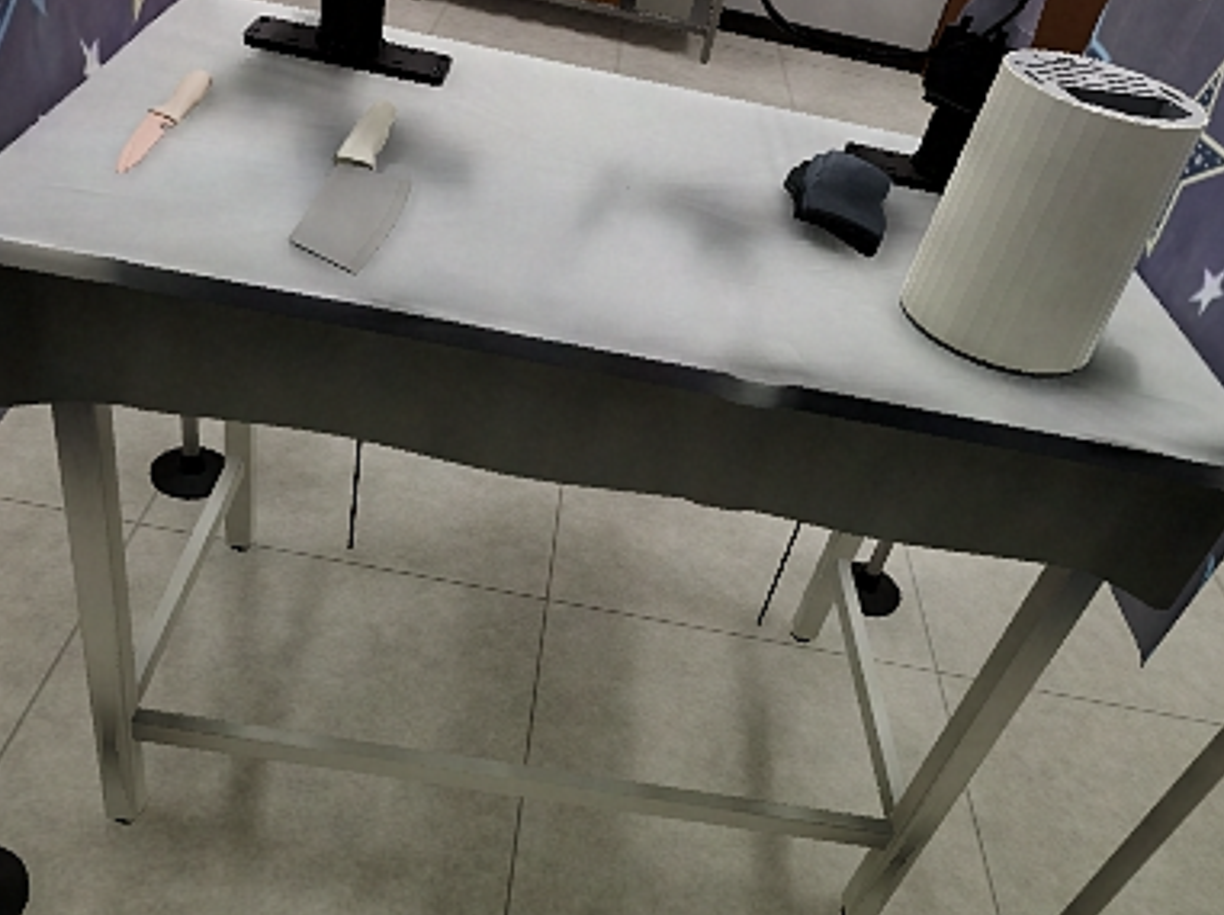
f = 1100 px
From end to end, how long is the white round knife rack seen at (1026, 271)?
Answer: 23.7 centimetres
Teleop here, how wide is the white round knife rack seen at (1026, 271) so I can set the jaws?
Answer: 14.6 centimetres
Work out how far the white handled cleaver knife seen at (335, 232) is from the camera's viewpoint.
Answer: 81.3 centimetres
